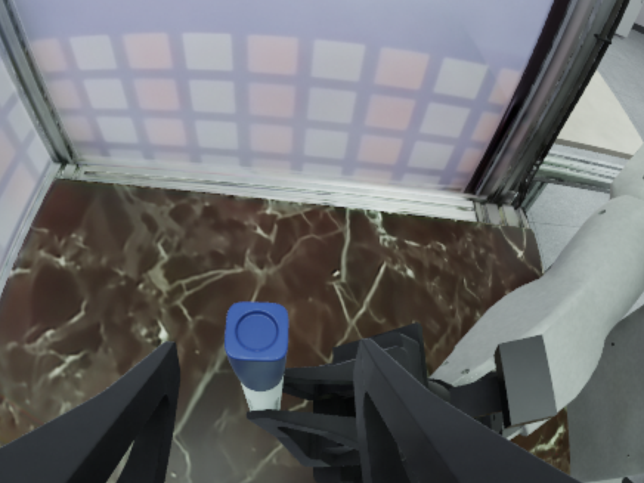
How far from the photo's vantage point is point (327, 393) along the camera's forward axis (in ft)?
0.729

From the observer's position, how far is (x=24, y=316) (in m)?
0.401

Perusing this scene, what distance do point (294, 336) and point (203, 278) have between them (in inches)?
4.89

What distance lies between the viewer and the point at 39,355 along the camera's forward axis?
1.251 ft

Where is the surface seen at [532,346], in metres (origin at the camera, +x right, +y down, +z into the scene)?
(0.107, 0.053, 0.189)

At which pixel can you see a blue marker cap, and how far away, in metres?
(259, 341), 0.101 metres

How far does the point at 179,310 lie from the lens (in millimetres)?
437

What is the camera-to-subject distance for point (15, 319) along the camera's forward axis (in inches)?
15.62

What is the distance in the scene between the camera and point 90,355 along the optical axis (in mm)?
394

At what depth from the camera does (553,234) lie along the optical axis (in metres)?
1.530

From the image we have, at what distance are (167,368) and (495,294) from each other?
1.550 feet

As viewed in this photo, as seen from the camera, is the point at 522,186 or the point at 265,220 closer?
the point at 265,220

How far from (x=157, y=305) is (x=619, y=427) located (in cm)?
55.6

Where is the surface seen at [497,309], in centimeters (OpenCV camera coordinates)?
(16.5, 6.5, 36.7)

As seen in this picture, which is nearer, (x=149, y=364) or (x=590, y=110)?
(x=149, y=364)

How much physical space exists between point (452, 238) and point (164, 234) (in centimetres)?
36.8

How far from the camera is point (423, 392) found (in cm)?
7.8

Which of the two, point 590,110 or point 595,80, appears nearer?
point 590,110
